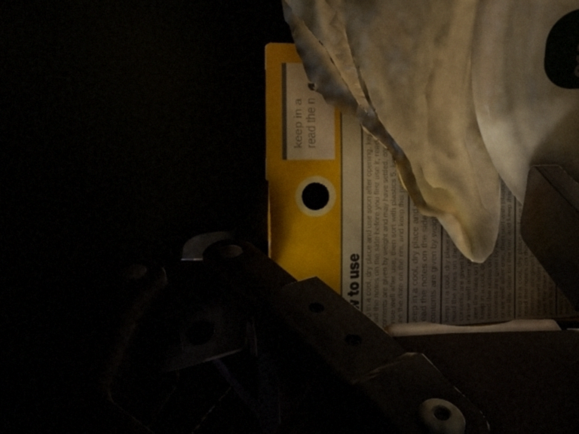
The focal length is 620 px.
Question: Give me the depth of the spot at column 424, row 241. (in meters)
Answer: 0.166

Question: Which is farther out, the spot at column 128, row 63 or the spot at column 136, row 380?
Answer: spot at column 128, row 63

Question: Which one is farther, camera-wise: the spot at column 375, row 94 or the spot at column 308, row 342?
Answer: spot at column 375, row 94

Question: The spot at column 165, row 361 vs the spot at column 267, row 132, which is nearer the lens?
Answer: spot at column 165, row 361

